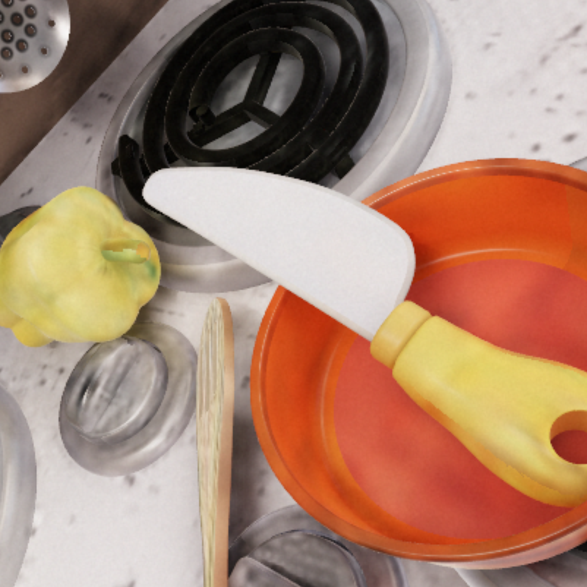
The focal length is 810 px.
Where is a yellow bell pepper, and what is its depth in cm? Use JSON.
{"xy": [62, 249], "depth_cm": 23.9}
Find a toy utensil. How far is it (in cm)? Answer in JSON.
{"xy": [287, 242], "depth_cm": 19.1}
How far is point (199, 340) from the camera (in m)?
0.262
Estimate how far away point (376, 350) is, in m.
0.174
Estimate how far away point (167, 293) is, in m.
0.278
